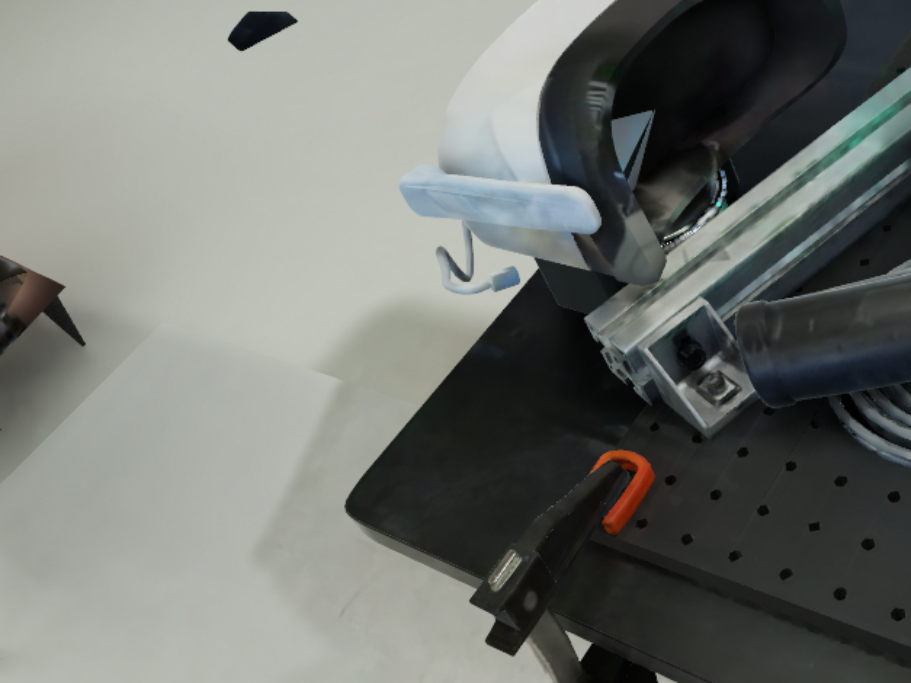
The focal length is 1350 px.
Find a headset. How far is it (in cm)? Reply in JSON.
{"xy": [605, 70], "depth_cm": 62.9}
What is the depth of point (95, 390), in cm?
223.3
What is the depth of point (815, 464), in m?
0.593
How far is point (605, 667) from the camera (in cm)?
62.8
